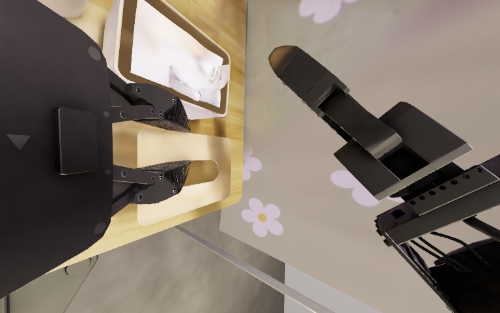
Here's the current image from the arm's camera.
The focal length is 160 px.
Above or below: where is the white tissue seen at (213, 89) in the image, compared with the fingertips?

above

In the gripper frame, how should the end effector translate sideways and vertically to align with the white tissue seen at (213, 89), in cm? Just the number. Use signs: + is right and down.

2.2, -8.4

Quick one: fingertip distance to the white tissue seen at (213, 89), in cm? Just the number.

9.5

